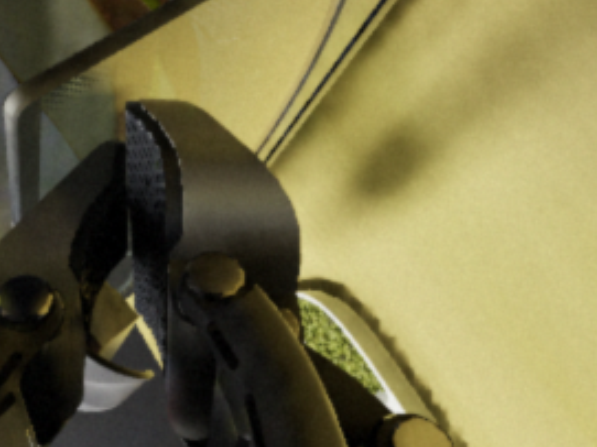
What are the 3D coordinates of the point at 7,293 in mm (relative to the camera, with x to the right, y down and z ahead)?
(-40, 10, 76)

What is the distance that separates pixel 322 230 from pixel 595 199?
0.484 feet

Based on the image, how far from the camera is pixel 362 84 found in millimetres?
279

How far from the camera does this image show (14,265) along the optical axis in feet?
0.295

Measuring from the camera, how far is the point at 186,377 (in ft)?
0.302

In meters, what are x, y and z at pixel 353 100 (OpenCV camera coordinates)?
(0.022, -0.058, 0.288)

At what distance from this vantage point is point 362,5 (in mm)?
193

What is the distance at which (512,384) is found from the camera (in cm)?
30.3

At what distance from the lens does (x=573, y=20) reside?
0.207 meters

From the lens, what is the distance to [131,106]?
9.3cm

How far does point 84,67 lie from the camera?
86mm
